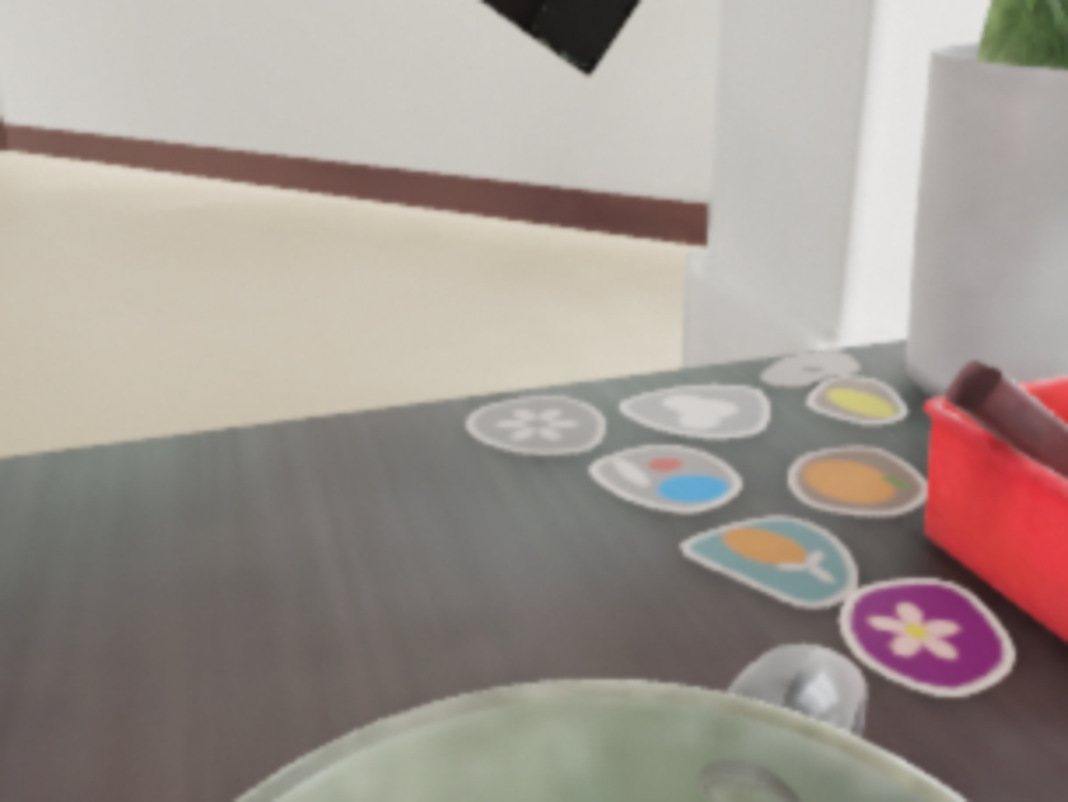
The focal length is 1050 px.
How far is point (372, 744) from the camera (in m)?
0.12
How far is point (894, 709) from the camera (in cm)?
31.4
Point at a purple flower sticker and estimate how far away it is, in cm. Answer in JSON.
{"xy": [954, 649], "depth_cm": 33.8}
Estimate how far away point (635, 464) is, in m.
0.46
